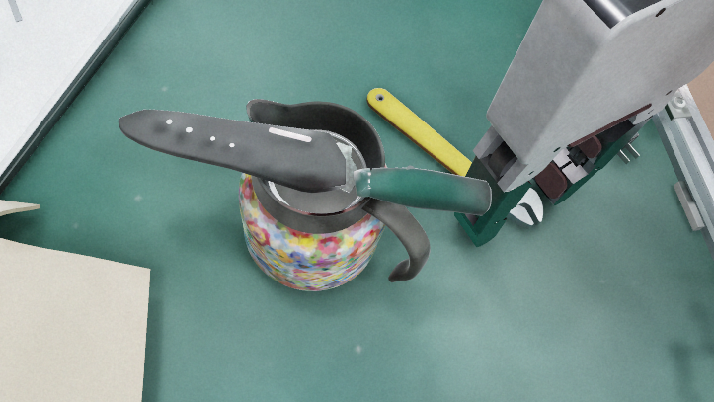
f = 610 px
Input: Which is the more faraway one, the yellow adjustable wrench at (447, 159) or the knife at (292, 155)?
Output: The yellow adjustable wrench, I'd say.
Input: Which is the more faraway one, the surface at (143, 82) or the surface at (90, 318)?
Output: The surface at (143, 82), I'd say.
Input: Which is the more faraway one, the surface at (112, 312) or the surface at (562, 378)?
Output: The surface at (562, 378), I'd say.
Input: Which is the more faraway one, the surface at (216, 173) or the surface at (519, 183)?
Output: The surface at (216, 173), I'd say.
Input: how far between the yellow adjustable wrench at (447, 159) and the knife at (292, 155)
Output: Around 20.9 cm, point to point.
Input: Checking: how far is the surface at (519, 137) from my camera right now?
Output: It's about 35.7 cm away.
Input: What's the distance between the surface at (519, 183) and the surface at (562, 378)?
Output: My estimate is 18.8 cm.
